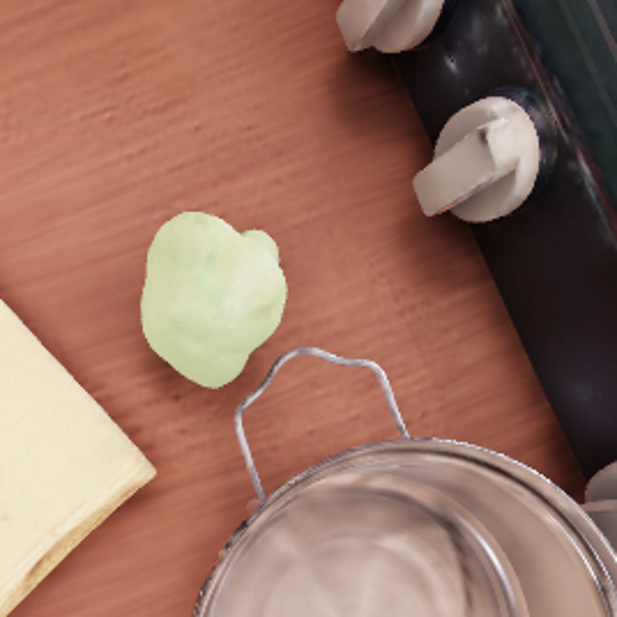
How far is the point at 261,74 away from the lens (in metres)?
0.167

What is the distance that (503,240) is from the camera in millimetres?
160

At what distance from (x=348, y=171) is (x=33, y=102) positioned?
0.284 feet

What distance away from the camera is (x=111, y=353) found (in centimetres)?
12.6

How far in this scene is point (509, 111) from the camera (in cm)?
14.1

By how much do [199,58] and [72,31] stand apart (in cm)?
3.4

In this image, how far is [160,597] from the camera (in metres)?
0.110

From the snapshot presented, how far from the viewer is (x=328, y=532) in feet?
0.423

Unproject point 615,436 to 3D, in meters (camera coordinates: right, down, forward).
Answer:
(0.070, 0.035, 0.145)

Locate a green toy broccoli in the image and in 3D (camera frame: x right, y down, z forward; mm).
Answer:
(203, 334), at (-23, 7, 108)

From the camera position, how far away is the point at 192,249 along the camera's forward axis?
0.350 feet

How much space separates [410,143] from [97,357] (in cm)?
10.8

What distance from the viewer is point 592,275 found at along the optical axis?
0.142 metres

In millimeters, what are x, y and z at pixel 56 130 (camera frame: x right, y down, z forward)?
(-69, -44, 141)
